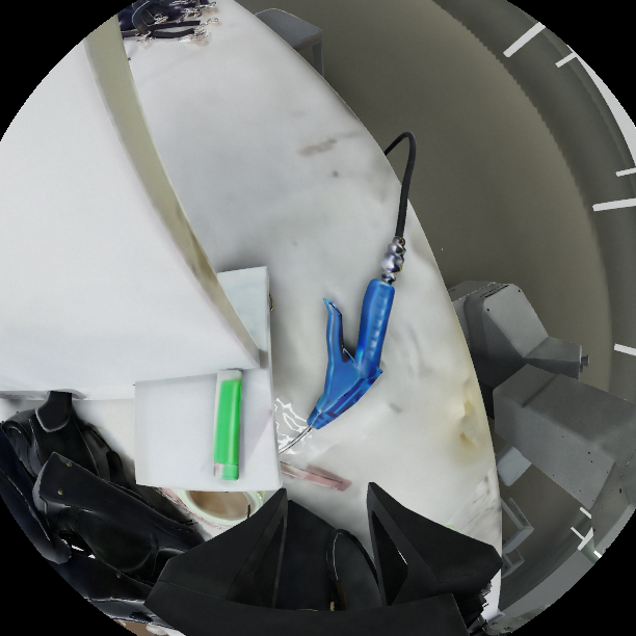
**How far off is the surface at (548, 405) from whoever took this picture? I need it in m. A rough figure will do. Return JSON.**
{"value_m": 0.36}

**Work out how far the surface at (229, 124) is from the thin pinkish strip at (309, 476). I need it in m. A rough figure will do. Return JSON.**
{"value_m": 0.46}

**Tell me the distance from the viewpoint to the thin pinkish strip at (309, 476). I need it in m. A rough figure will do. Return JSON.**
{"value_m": 0.29}

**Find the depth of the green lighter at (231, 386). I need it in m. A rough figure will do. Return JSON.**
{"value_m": 0.18}

